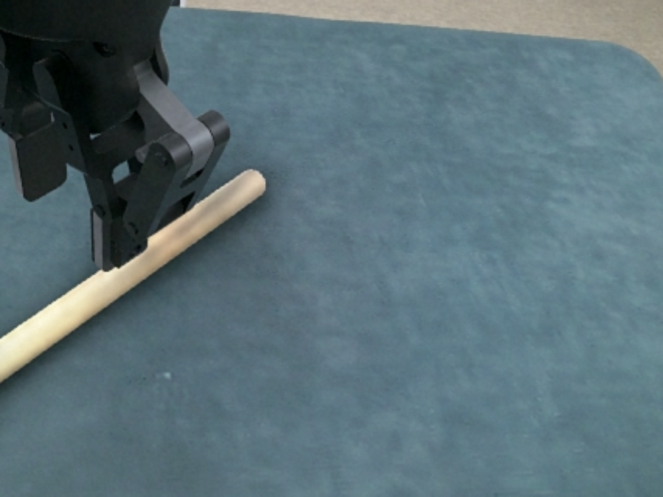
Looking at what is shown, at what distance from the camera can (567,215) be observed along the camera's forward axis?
1.657ft

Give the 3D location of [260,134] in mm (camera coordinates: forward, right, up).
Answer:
(499, -44, 70)

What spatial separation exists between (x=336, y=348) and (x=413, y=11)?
1.57m

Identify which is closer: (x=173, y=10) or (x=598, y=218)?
(x=598, y=218)

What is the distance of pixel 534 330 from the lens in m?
0.45

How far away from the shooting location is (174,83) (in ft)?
1.68

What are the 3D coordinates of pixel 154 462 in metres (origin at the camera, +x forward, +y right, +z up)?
(0.359, -0.078, -0.095)

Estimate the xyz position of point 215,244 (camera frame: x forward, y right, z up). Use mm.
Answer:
(440, -63, 2)

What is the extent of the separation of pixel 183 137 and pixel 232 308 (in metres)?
0.18

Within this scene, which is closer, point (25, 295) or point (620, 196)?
point (25, 295)

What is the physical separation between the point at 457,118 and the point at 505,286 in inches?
5.35

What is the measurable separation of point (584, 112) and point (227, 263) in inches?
11.32

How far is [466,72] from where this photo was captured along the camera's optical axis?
22.66 inches

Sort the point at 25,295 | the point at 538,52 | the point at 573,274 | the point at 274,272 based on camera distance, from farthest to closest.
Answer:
1. the point at 538,52
2. the point at 573,274
3. the point at 274,272
4. the point at 25,295

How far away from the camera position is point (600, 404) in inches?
16.64

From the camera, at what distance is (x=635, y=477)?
0.40 m

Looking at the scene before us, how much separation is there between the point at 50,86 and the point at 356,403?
0.697 ft

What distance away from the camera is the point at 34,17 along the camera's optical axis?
0.23m

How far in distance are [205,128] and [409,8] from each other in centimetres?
169.2

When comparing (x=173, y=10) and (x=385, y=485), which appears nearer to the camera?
(x=385, y=485)

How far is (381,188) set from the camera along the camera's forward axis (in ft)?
1.61

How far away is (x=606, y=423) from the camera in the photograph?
41.6 centimetres

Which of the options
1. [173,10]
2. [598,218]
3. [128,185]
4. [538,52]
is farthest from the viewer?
[538,52]
